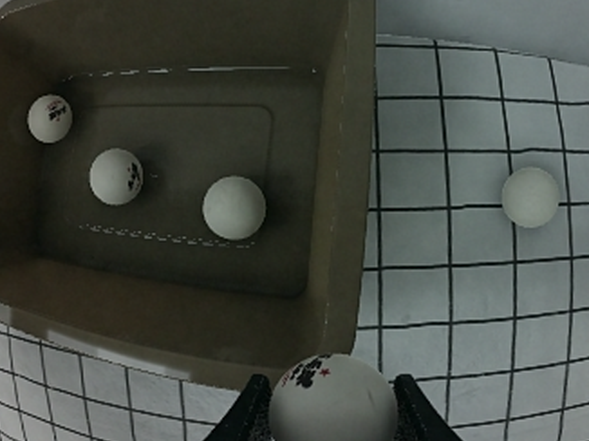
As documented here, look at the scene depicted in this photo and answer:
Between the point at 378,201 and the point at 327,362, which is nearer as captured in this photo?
the point at 327,362

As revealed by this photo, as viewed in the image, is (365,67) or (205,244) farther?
(205,244)

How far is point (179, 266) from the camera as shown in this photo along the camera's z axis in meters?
0.268

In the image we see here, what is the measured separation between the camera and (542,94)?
0.238 m

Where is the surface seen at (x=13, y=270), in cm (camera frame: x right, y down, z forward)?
(-21.8, 4.2, 24.6)

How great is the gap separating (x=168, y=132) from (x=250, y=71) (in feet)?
0.248

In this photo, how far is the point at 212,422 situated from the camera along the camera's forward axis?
0.259 meters

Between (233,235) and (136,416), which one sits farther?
(136,416)

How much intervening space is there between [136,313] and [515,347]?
248 mm

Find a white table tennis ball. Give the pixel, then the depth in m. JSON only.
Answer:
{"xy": [329, 400], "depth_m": 0.094}

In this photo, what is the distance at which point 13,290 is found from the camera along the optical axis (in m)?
0.212

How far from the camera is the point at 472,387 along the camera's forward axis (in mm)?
234

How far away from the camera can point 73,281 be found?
0.246 metres

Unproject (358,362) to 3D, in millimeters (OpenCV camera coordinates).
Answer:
(18, 42, 108)

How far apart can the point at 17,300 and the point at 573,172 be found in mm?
389

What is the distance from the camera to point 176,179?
271 millimetres

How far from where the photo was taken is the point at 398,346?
0.799ft

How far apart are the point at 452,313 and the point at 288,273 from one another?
11.3 cm
